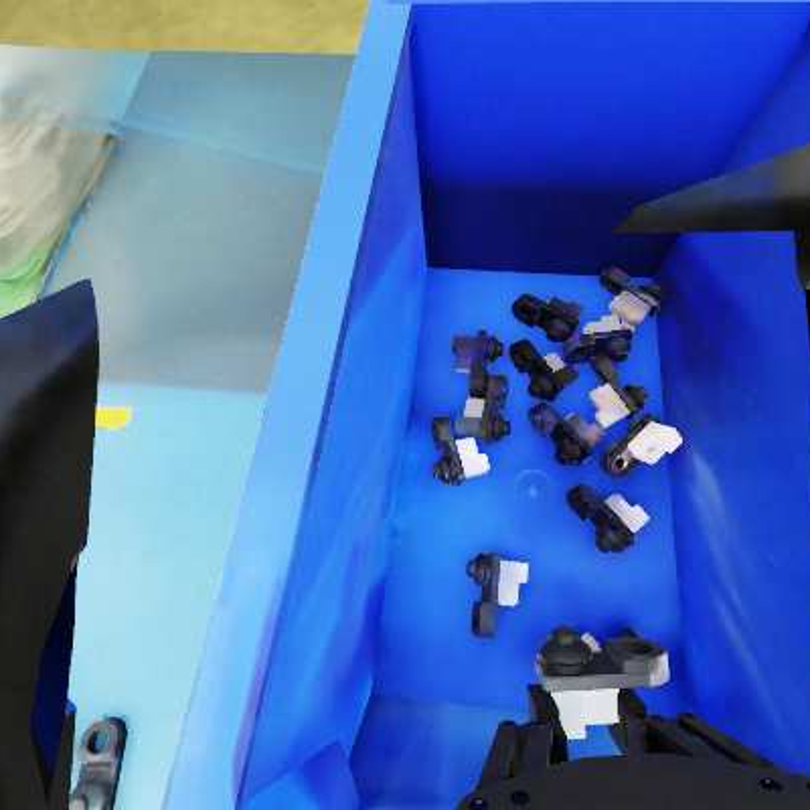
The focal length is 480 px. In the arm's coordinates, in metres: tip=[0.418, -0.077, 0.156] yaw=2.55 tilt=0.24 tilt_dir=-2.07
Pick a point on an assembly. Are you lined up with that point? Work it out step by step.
Assembly: pixel (596, 339)
Spot straight below the gripper: (543, 669)
Gap right in the picture ≈ 0.056 m
Gap up in the picture ≈ 0.193 m
Picture right, in the arm's axes = (cos(yaw), sin(yaw)) = (cos(2.55), sin(2.55)) = (-0.830, 0.558)
Picture up, in the arm's axes = (-sin(yaw), cos(yaw)) = (-0.558, -0.830)
Move = gap right · picture right + gap up · picture up = 0.056 · (-0.830, 0.558) + 0.193 · (-0.558, -0.830) = (-0.154, -0.129) m
Target = tip + move = (0.418, -0.077) + (-0.154, -0.129) = (0.264, -0.206) m
Distance to move = √((-0.154)² + (-0.129)²) = 0.201 m
Lined up (within 0.02 m)? 0.201 ≥ 0.02, so no
